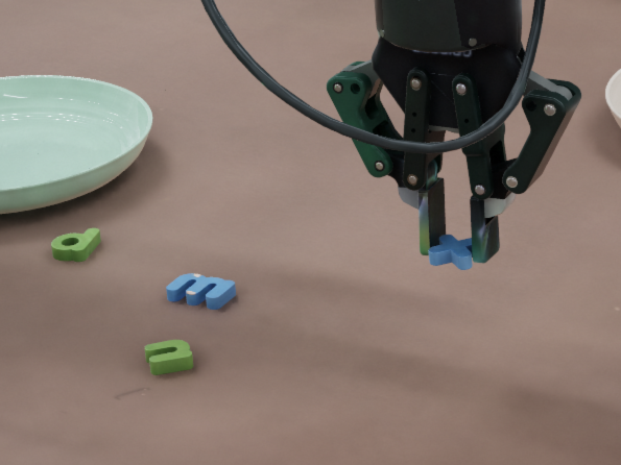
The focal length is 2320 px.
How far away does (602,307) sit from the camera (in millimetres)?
1320

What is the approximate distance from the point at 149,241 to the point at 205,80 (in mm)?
270

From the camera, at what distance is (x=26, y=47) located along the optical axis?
1773 millimetres

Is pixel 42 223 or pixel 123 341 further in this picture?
pixel 42 223

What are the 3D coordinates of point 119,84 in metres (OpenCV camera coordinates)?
(-0.139, -0.107, 1.688)

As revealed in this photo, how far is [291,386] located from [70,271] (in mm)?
210

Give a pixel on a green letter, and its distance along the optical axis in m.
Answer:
(86,244), 1.424 m

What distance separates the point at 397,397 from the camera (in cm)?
124.1

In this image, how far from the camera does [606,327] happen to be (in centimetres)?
129.6

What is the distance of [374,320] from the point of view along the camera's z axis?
4.343 feet

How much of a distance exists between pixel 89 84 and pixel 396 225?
28.9 cm

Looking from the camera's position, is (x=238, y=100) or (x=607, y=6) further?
(x=607, y=6)

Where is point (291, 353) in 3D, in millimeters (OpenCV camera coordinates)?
(-10, 68, 1294)

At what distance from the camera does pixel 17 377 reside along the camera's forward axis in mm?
1290

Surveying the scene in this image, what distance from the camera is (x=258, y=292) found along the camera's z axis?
1.366 m

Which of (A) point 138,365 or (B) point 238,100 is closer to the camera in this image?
(A) point 138,365

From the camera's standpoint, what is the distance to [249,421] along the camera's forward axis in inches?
48.35

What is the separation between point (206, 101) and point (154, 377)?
406mm
